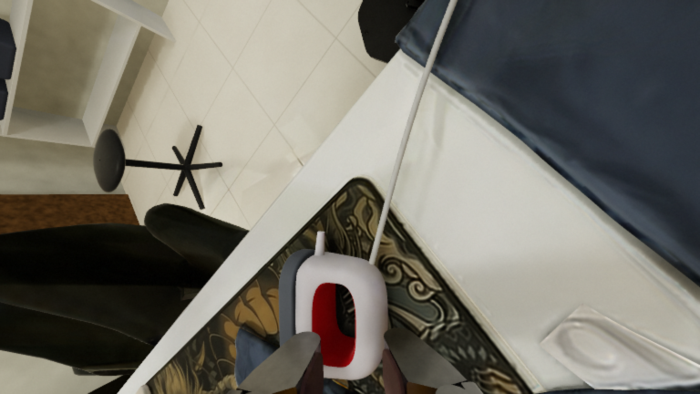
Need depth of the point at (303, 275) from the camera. 193 millimetres
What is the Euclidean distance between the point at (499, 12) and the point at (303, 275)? 248 millimetres
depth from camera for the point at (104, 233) 366 millimetres
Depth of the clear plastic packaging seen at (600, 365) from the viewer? 150 millimetres
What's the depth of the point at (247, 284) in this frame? 307 millimetres
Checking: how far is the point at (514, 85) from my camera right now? 164 millimetres
